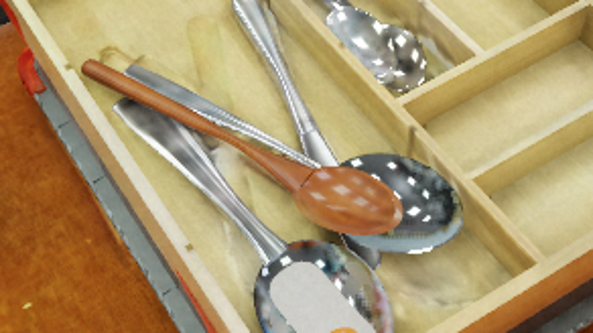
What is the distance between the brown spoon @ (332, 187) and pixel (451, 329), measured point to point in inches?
Roughly 4.3 in.
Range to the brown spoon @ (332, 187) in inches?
The brown spoon @ (332, 187) sits about 21.8 in away.
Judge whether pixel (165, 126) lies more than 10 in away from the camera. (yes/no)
Yes.
